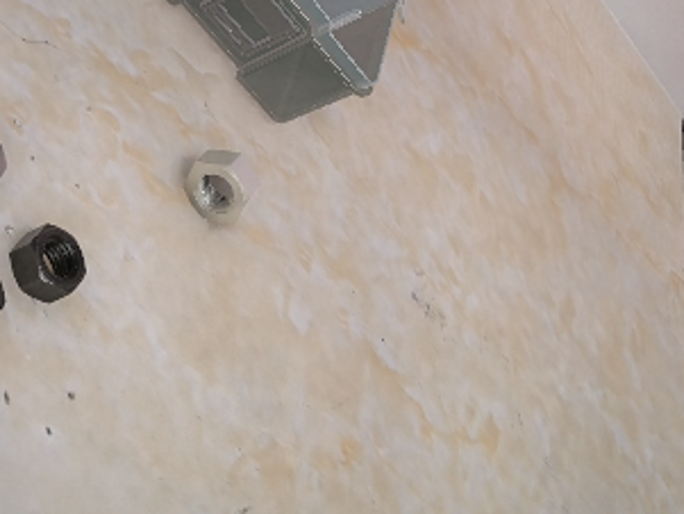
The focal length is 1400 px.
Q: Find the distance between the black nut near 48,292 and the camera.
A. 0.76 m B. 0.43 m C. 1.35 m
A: B
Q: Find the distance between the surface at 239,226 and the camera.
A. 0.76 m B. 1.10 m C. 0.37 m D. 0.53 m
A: D
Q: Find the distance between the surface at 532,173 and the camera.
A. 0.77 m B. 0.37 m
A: A
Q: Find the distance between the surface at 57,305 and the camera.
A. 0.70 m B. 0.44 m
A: B
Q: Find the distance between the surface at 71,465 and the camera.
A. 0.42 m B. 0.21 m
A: A
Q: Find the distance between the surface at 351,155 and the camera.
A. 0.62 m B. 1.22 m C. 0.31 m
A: A
